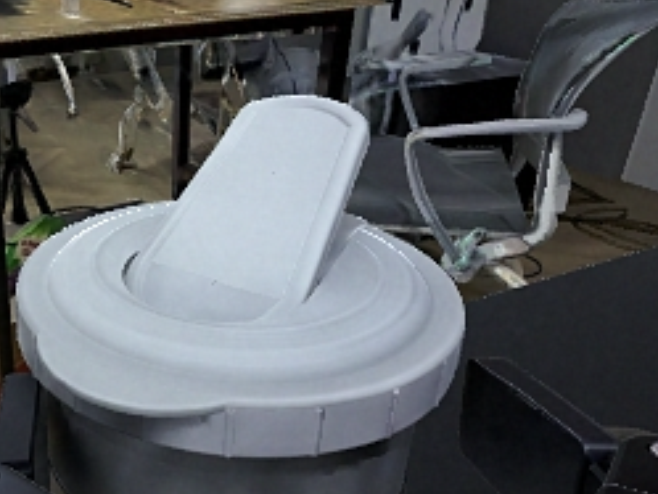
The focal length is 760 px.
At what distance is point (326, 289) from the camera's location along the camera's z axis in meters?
0.146

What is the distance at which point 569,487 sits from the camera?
5.42 inches

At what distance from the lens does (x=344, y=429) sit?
12.3cm

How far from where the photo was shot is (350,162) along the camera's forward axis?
0.162 m

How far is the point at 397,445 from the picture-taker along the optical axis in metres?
0.146

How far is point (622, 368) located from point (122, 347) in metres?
0.538

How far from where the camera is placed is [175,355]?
0.396 feet

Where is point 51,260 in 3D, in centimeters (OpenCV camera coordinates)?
(-5.8, 0.3, 15.0)

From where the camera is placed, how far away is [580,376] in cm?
59.0

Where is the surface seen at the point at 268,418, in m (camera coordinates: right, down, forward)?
(-0.010, 0.026, 0.117)

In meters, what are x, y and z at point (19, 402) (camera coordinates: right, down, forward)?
(-0.055, 0.028, 0.126)

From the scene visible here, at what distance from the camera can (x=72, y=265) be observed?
0.143 m

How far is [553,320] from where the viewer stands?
0.660 metres
